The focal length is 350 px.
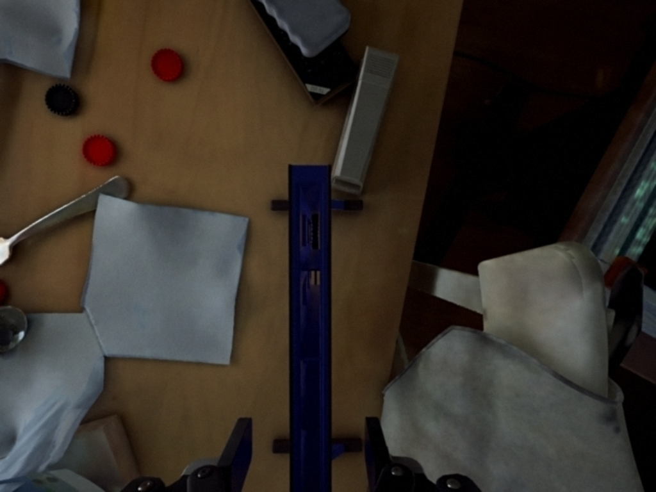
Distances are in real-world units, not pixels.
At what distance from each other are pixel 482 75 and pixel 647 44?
0.695m

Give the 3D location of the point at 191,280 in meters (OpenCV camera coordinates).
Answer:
(-0.147, 0.038, 0.376)

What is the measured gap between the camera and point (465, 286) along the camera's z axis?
0.349 m

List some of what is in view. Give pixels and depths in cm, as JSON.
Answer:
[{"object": "blue grid rack", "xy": [319, 448], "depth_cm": 19.2}, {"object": "red disc", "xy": [170, 67], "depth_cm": 36.8}, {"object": "napkin", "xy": [137, 312], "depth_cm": 37.5}]

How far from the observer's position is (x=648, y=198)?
1.236 feet

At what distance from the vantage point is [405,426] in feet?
1.161

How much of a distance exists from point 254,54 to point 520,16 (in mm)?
1144

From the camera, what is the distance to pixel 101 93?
37.2 cm

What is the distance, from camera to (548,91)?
43.79 inches

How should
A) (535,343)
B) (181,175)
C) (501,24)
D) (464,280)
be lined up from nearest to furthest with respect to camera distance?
(535,343), (464,280), (181,175), (501,24)

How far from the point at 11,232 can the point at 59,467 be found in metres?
0.252

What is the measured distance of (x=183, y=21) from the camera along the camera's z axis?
37.1 centimetres

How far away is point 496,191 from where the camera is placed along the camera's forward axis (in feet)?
2.685

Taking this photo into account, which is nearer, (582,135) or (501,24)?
(582,135)

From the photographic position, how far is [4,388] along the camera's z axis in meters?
0.375

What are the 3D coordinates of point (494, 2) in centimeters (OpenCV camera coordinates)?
(53.0, -77.5, 111.0)

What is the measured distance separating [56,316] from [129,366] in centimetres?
9.4

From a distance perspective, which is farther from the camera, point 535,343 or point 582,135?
point 582,135
